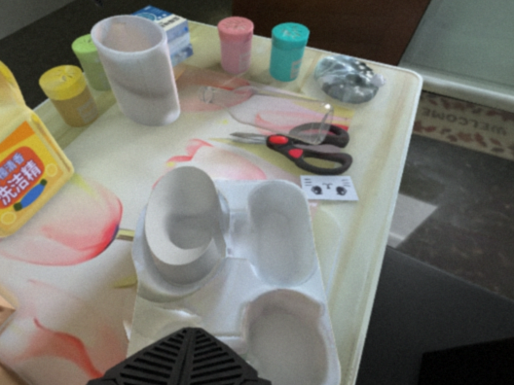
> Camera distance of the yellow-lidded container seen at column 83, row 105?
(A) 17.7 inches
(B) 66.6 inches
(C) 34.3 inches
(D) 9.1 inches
A
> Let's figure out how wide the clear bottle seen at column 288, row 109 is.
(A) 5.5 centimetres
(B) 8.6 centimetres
A
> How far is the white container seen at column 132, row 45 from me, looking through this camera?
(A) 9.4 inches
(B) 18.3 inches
B
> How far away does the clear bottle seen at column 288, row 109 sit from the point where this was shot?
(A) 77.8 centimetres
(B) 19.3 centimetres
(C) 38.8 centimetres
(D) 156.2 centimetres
C
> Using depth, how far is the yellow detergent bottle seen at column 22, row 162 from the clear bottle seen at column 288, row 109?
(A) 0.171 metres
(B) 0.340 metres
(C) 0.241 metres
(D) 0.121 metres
B
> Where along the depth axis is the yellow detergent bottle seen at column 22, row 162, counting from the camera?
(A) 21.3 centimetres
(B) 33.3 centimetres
B
